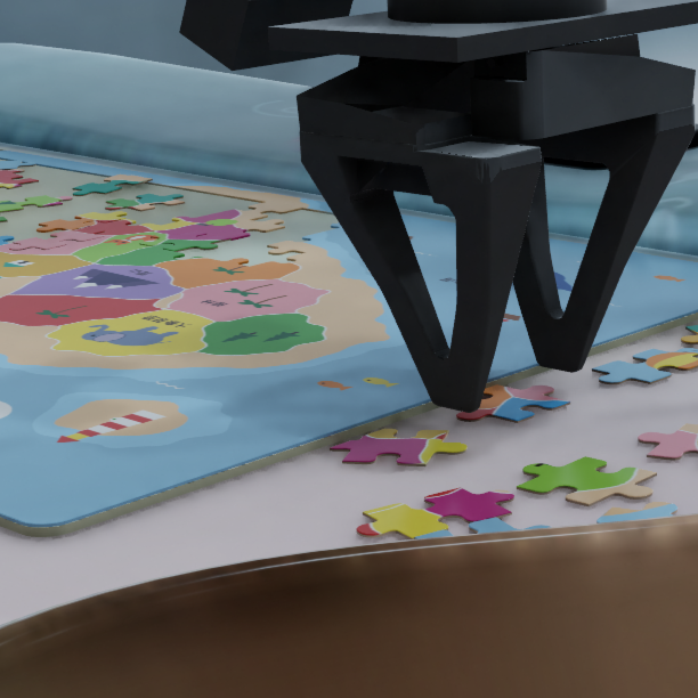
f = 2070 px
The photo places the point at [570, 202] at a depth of 76.1 centimetres.
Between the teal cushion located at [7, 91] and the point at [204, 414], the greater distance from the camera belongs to the teal cushion located at [7, 91].
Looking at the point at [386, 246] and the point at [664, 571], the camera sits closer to the point at [664, 571].
